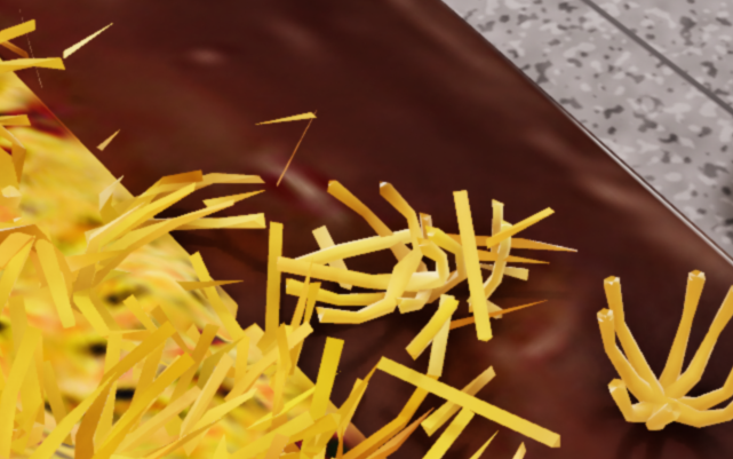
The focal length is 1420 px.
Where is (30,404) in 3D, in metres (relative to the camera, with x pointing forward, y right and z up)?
(0.150, -0.035, -0.018)

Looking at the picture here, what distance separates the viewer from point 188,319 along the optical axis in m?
0.191

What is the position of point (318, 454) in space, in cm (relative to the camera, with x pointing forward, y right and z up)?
(17.4, -0.6, -2.8)

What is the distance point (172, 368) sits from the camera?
0.153 metres

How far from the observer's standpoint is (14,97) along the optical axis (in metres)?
0.225

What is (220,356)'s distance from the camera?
0.175 metres

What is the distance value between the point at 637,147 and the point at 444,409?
522 mm

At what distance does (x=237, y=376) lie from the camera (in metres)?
0.184

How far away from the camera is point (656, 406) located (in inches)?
7.32

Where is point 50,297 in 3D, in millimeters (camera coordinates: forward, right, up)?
(192, -42, -9)

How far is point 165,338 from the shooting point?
0.158m

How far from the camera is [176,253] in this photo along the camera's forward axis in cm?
20.6

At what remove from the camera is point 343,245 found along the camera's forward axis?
197 millimetres

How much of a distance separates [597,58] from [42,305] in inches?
22.32
